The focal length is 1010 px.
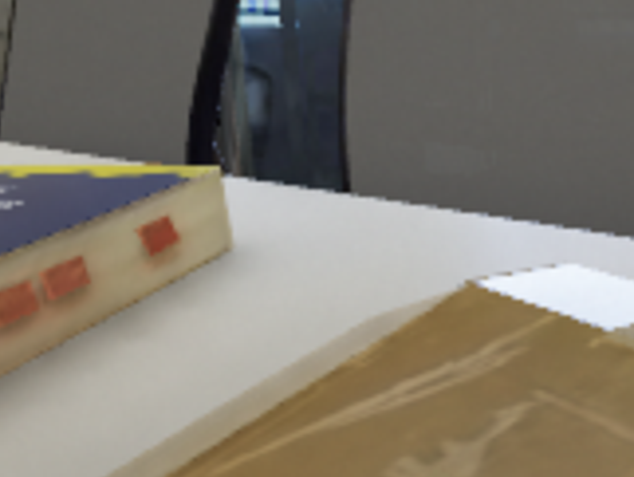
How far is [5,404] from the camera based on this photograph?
43.4cm

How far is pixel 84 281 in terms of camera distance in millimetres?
495

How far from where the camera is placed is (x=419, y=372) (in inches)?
10.01

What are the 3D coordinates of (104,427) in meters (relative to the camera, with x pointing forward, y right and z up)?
(0.402, -0.072, -0.066)

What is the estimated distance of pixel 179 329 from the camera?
0.491 meters

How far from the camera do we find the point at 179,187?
0.560m

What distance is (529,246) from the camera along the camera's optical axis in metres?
0.553

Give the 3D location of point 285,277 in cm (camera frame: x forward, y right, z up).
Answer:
(54.5, -1.3, -1.9)

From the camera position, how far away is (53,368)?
1.519 feet

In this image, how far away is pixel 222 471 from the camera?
0.803 feet

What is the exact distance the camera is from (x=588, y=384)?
0.745ft
